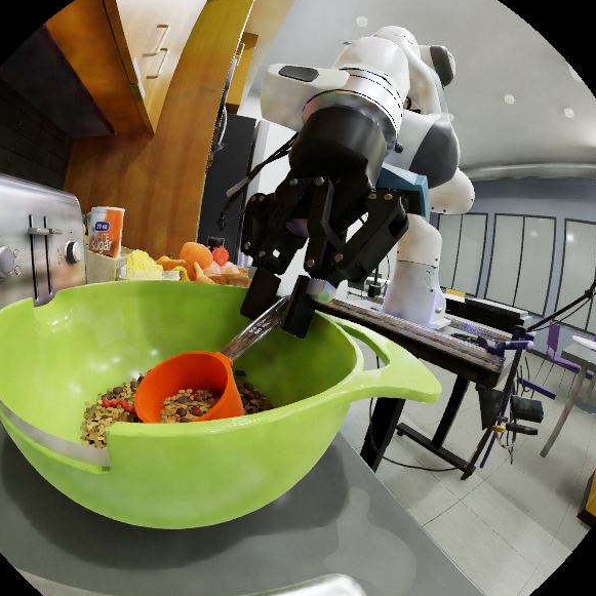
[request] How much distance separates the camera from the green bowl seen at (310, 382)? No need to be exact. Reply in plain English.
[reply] By my estimate, the green bowl seen at (310, 382) is 16 cm from the camera.
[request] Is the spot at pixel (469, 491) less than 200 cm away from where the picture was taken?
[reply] yes
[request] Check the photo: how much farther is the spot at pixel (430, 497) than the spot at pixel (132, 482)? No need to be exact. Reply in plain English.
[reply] The spot at pixel (430, 497) is more remote from the camera than the spot at pixel (132, 482) by 84 cm.
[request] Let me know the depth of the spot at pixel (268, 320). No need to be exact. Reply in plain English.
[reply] The depth of the spot at pixel (268, 320) is 17 cm.
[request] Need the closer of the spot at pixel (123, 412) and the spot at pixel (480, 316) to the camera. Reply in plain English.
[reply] Of the spot at pixel (123, 412) and the spot at pixel (480, 316), the one in front from the camera's view is the spot at pixel (123, 412).
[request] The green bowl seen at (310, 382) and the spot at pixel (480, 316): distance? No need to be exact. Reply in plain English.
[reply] A straight line from the green bowl seen at (310, 382) to the spot at pixel (480, 316) would be 93 cm long.
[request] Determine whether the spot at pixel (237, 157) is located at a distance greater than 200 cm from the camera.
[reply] no
